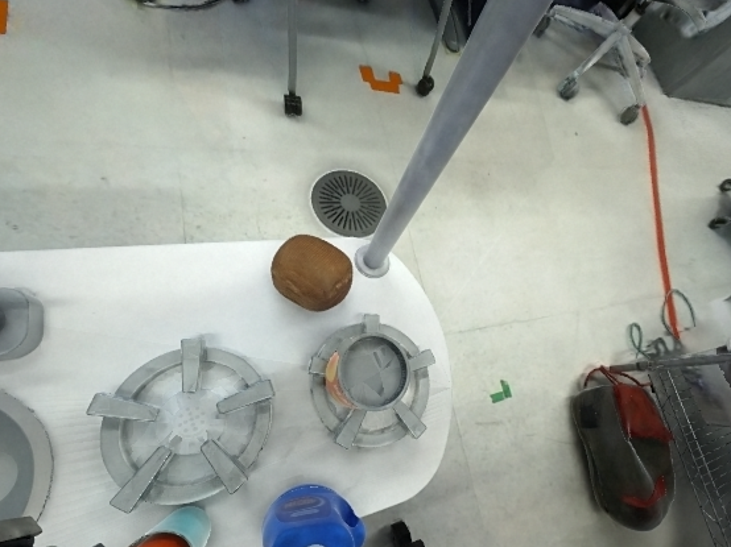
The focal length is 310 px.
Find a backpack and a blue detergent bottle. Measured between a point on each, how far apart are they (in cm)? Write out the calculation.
Backpack: pixel (620, 434), depth ≈ 80.2 cm
Blue detergent bottle: pixel (323, 508), depth ≈ 23.6 cm
Difference across the image ≈ 68.9 cm
Depth difference = 80.2 - 23.6 = 56.6 cm
Distance = √(difference across the image² + depth difference²) = √(68.9² + 56.6²) = 89.2 cm
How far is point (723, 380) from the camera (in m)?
0.825
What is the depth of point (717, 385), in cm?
84.1
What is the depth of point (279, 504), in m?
0.254
